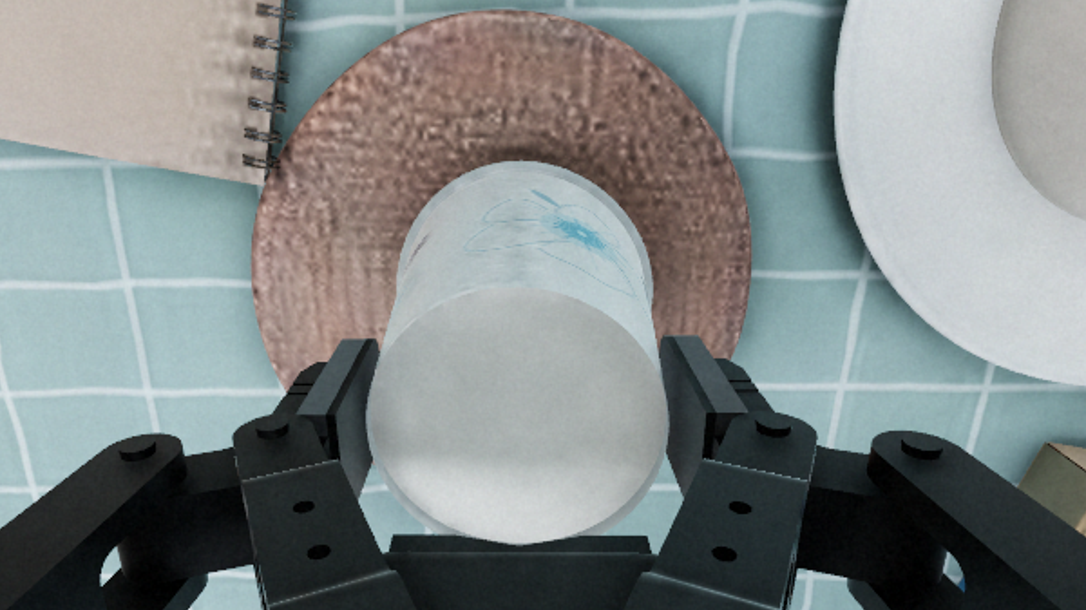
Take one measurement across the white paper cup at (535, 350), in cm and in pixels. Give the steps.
Actual span ~ 5.2 cm
Opposite edges: (375, 370), (654, 336)
Span in pixels = sqrt((654 - 375)**2 + (370 - 336)**2) = 281 px
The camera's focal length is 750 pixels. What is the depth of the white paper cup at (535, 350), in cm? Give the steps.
Depth = focal length * actual span / span in pixels = 750 * 5.2 / 281 = 13.9 cm
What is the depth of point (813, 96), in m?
0.218
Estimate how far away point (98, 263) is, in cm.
24.4
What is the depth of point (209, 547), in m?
0.111
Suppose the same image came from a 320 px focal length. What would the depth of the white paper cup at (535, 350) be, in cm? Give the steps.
Depth = focal length * actual span / span in pixels = 320 * 5.2 / 281 = 5.9 cm
